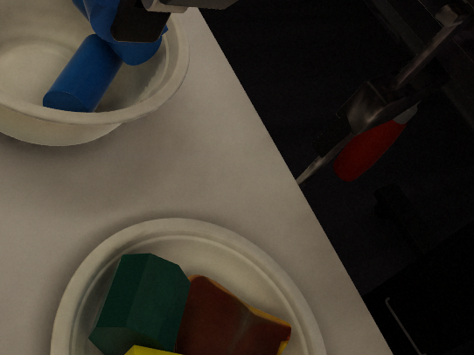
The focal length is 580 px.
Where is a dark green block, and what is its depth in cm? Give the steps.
Pixel: (125, 323)
Edge pixels: (104, 295), (180, 323)
Apparent span = sqrt((180 - 104)^2 + (323 - 295)^2) = 81 px
Actual span ≈ 3.9 cm
Distance from the camera = focal length * actual span / apparent span = 580 * 3.9 / 81 = 27.9 cm
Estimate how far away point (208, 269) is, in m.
0.336
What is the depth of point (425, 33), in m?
0.335
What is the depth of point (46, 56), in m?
0.383
